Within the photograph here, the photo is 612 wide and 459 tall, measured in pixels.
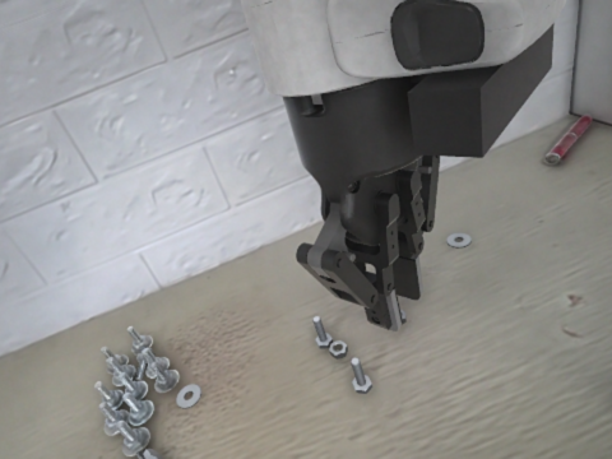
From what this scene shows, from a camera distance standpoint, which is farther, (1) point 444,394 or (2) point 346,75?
(1) point 444,394

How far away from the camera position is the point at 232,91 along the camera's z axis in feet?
1.212

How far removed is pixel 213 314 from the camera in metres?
0.378

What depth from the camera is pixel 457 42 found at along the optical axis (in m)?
0.146

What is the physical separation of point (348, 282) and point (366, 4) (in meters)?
0.131

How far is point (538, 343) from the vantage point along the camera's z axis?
10.89 inches

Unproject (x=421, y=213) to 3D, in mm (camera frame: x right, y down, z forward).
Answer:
(72, -10, 267)

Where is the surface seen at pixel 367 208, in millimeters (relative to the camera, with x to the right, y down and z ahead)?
(33, -11, 227)

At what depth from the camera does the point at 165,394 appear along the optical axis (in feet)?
1.031

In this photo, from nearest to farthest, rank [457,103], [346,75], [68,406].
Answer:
[457,103]
[346,75]
[68,406]

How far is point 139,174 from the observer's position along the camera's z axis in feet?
1.230

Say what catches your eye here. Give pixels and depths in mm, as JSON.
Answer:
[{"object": "silver bolt", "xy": [361, 381], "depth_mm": 273}, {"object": "red cylinder", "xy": [562, 147], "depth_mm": 437}]

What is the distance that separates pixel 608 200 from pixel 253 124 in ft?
1.031

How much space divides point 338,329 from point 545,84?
0.368 meters

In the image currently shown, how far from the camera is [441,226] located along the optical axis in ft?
1.308

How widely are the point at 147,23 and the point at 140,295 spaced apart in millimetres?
267

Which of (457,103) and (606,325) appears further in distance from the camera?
(606,325)

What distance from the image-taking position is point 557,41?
1.499 ft
